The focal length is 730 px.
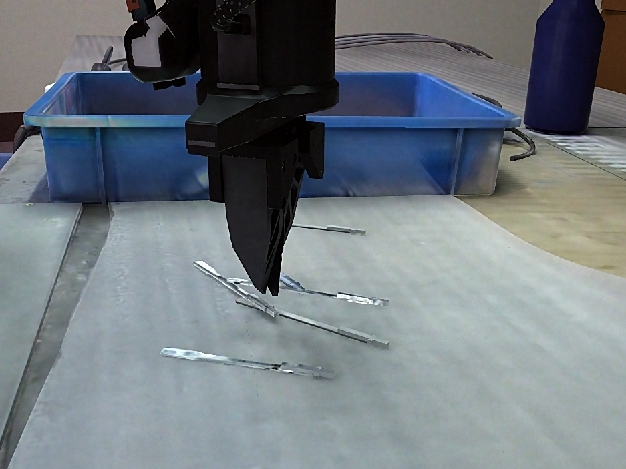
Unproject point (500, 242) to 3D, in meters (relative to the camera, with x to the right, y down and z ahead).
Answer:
(0.144, 0.006, 0.561)

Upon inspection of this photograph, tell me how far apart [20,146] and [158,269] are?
15.98 inches

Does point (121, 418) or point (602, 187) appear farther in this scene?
point (602, 187)

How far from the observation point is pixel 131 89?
84.6 cm

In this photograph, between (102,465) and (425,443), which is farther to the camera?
(425,443)

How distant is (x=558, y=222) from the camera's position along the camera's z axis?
0.624 m

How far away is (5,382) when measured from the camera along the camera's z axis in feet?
1.172

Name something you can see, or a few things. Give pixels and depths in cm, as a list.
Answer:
- dark blue bottle (574, 66): 92.4 cm

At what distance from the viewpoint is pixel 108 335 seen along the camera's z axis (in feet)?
1.336

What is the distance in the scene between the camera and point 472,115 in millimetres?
740

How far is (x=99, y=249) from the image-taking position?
532mm

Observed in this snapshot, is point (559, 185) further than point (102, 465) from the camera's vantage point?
Yes

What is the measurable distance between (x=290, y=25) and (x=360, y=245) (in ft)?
0.809

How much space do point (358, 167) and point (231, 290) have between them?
0.229 m

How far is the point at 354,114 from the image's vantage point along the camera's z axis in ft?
2.999

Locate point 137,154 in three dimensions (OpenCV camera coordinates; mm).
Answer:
(-149, -68, 614)

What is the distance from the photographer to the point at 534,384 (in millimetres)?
375

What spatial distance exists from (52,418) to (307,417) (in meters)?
0.118
